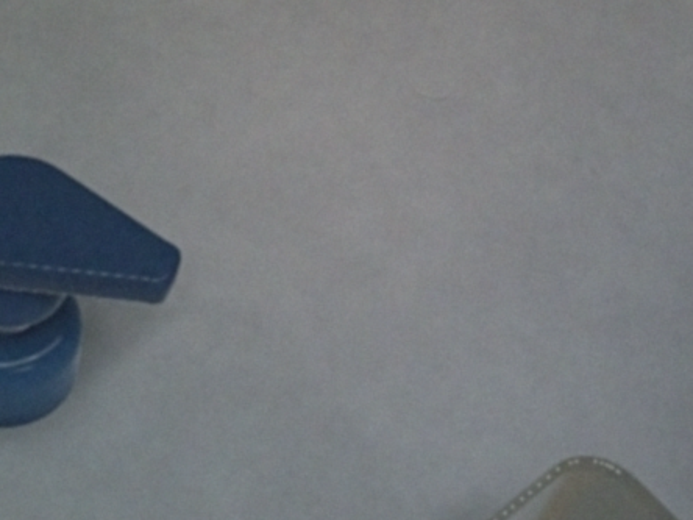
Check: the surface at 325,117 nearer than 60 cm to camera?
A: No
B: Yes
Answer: B
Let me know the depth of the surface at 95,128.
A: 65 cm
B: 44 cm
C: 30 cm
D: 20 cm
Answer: B
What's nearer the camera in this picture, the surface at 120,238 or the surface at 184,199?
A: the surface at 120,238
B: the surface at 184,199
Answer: A
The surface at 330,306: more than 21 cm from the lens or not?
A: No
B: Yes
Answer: B
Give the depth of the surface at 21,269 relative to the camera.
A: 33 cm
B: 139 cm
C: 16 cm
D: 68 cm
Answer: A
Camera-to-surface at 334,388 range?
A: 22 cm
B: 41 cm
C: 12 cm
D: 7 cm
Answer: B
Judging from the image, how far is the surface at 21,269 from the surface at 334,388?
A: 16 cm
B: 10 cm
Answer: B
